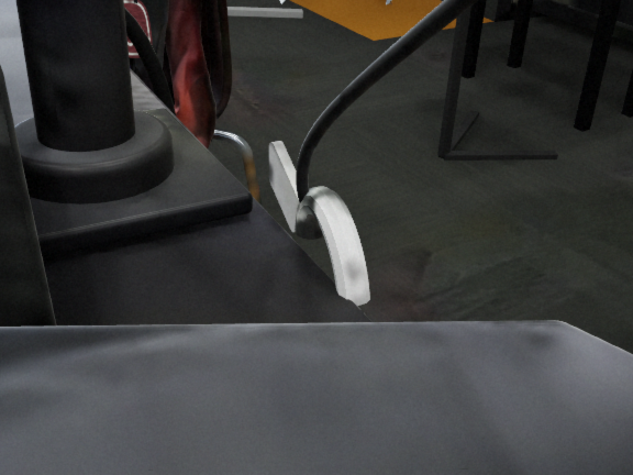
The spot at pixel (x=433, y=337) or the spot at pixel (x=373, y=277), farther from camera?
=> The spot at pixel (x=373, y=277).
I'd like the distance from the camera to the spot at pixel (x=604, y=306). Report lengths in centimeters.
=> About 162.2 cm.
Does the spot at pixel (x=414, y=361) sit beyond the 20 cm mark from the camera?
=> No.
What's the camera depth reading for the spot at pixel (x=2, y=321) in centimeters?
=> About 13.2 cm.
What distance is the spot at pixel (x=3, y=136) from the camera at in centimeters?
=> About 17.6 cm.
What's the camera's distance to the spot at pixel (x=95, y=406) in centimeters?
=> About 9.3 cm.
